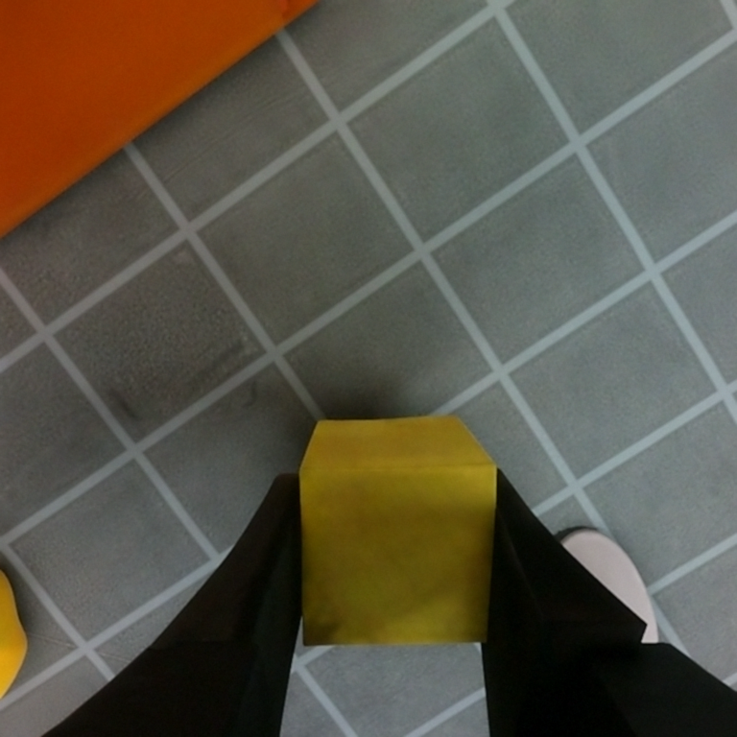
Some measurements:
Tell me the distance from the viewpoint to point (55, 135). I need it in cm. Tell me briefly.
The distance between the lens and point (55, 135) is 10.0 cm.
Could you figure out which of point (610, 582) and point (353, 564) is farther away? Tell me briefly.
When point (610, 582) and point (353, 564) are compared by camera distance, the farther is point (610, 582).
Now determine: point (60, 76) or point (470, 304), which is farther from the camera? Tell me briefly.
Comparing point (470, 304) and point (60, 76), the more distant object is point (470, 304).
